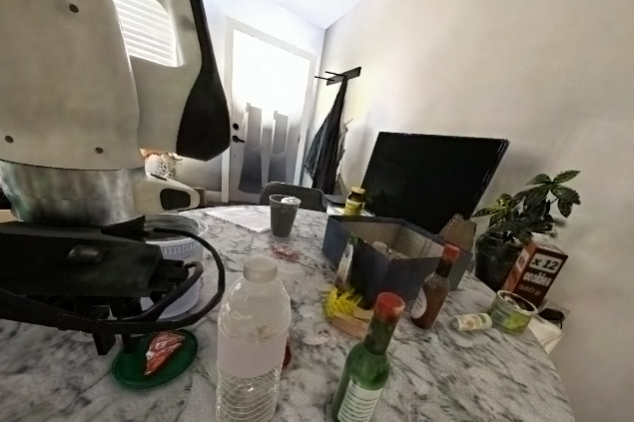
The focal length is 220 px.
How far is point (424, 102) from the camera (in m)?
1.57
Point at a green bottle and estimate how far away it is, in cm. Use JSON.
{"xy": [364, 383], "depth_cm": 22.4}
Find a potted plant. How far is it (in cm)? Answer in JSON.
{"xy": [489, 249], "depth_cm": 81.7}
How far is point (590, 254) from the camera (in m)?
0.88
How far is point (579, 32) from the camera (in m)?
0.91
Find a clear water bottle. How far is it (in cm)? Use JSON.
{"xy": [260, 354], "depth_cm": 19.3}
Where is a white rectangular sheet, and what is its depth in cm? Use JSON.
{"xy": [243, 214], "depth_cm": 82.9}
